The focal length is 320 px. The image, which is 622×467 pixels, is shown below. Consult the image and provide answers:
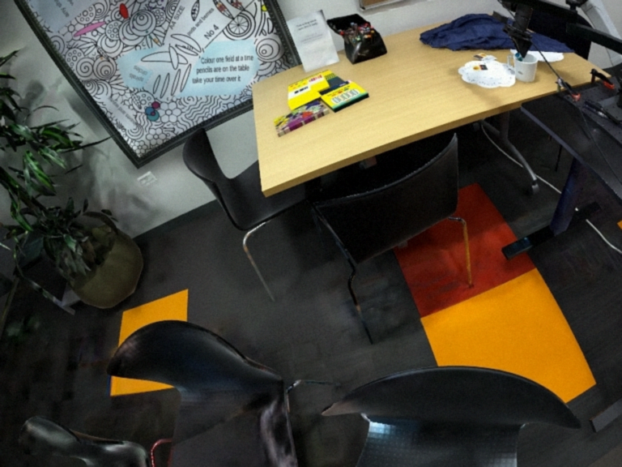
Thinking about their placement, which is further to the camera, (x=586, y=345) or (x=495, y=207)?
(x=495, y=207)

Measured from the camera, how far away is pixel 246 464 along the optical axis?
77.3cm

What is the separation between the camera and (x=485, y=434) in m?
0.611

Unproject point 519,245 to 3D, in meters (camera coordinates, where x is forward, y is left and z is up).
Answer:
(1.191, -0.902, -0.051)

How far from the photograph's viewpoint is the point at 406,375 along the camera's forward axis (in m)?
0.472

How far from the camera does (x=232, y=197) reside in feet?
4.744

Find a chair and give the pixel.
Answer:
(398,407)

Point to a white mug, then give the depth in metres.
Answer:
(527, 67), 0.854 metres

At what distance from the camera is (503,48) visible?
107.6cm

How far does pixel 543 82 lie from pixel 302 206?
4.860ft

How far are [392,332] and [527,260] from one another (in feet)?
2.394

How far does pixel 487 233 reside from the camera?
1.436 meters

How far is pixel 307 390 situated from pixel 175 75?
66.49 inches

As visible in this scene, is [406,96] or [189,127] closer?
[406,96]

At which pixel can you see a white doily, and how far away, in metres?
(504, 73), 0.980 metres

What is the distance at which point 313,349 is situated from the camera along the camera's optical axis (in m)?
1.398

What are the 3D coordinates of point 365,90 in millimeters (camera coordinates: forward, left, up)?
(1165, -214, 561)

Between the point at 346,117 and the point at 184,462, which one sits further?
the point at 346,117

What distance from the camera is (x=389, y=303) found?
4.629ft

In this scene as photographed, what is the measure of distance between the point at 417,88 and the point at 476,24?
562mm
